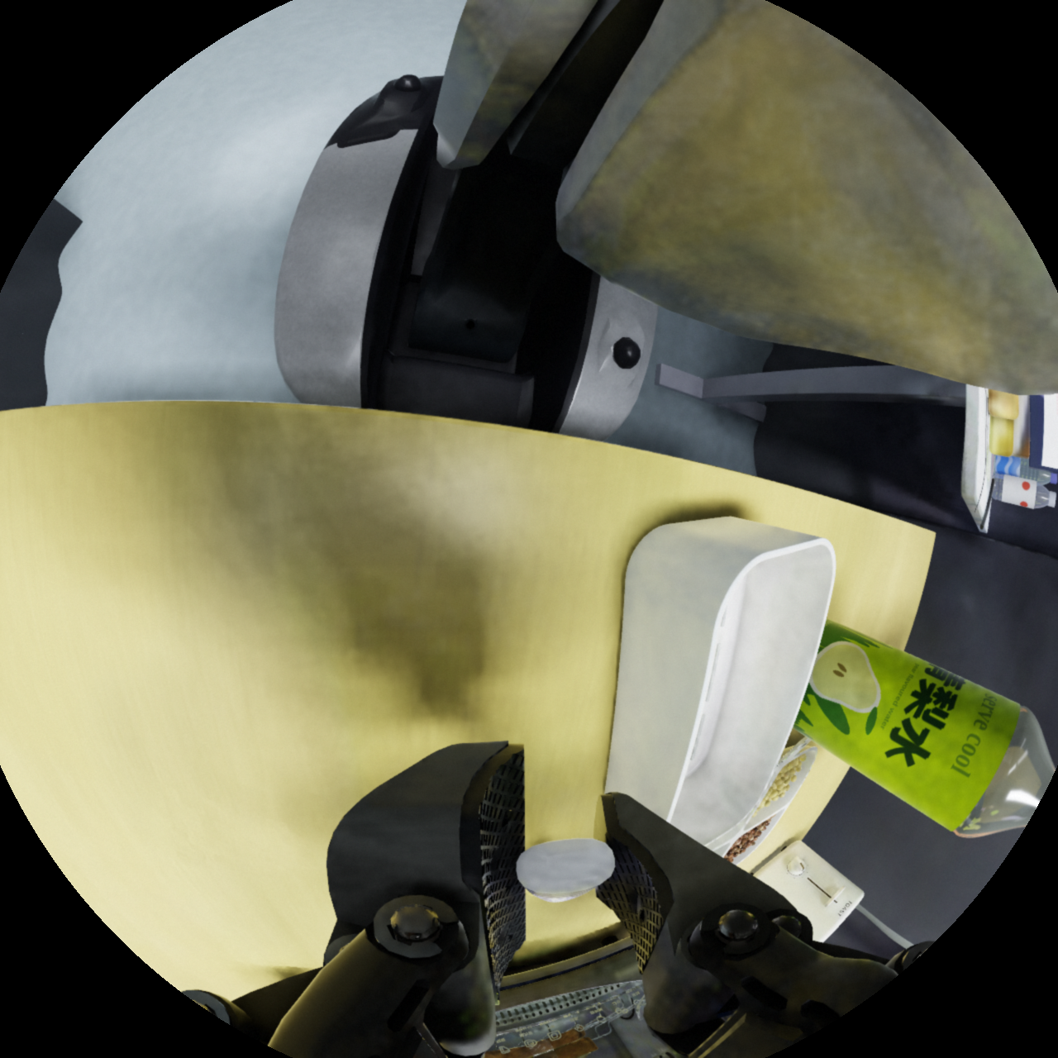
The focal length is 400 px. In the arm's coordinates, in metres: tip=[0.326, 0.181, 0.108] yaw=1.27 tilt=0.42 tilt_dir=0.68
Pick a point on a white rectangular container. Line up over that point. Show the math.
White rectangular container: at (709, 749)
Going straight down, the gripper lands at: (488, 682)
Error right in the image ≈ 0.120 m
Error up in the image ≈ -0.080 m
Image right, in the arm's axes = (cos(yaw), sin(yaw)) = (cos(1.27), sin(1.27)) = (0.296, 0.955)
Image up, in the arm's axes = (-sin(yaw), cos(yaw)) = (-0.955, 0.296)
Move = error right × image right + error up × image up = 0.120 × (0.296, 0.955) + (-0.080) × (-0.955, 0.296) = (0.112, 0.091) m
New position = tip + move = (0.326, 0.181) + (0.112, 0.091) = (0.438, 0.272) m
Distance to move = √(0.112² + 0.091²) = 0.144 m
Lined up to begin with (within 0.02 m)? 0.144 ≥ 0.02, so no
